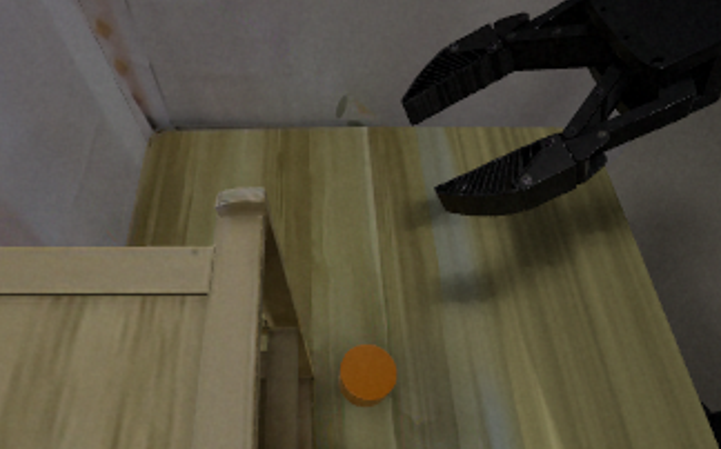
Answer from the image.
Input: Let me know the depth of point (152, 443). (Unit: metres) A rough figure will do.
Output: 0.13
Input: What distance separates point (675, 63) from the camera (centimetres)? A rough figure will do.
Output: 25
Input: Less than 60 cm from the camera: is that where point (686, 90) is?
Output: yes
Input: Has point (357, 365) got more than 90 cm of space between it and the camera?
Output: no
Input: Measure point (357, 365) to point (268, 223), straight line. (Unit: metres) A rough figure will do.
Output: 0.24
